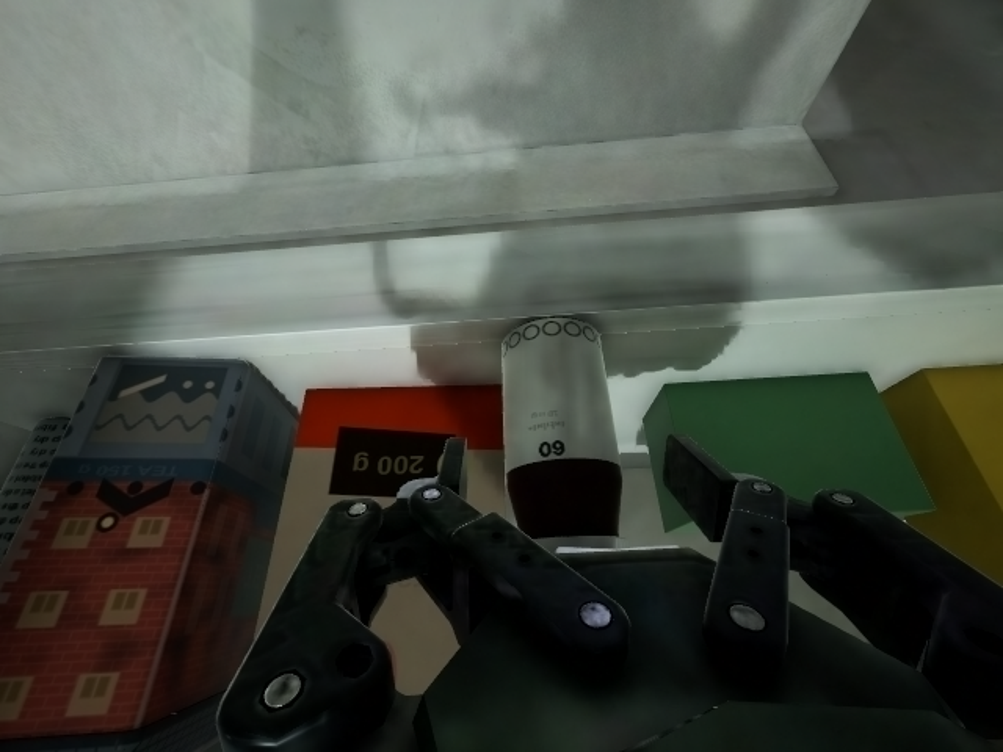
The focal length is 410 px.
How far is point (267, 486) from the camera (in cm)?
24.0
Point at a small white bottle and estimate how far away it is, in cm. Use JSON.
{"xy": [555, 447], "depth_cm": 15.7}
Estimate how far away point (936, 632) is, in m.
0.073
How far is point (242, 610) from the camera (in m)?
0.215
